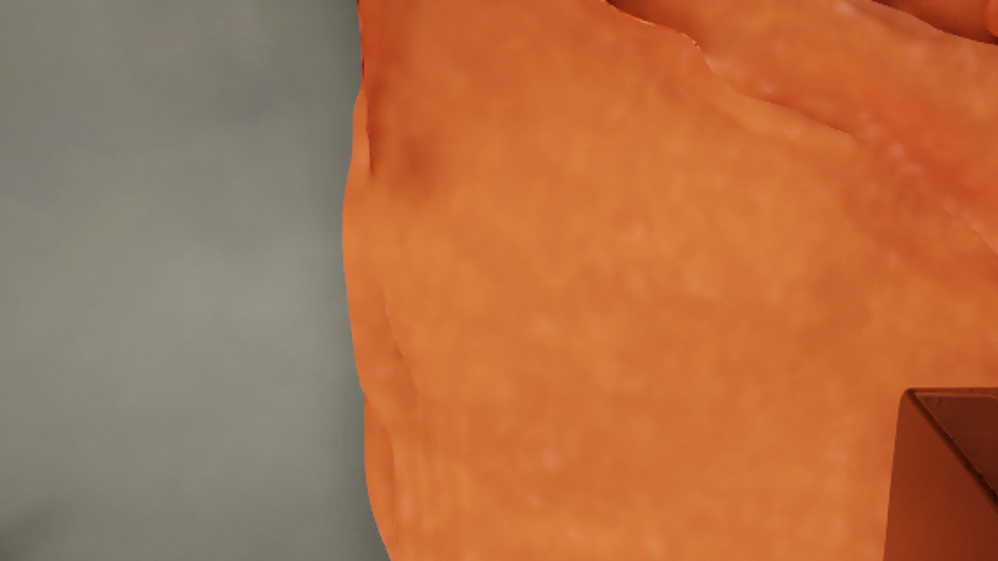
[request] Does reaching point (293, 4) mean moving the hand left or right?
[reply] left
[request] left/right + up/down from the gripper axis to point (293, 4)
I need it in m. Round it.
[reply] 0.02 m to the left, then 0.03 m up
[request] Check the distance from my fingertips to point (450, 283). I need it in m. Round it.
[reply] 0.03 m
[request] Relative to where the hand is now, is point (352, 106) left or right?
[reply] left
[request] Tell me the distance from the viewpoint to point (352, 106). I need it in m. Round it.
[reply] 0.13 m
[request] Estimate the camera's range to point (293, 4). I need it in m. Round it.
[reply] 0.13 m
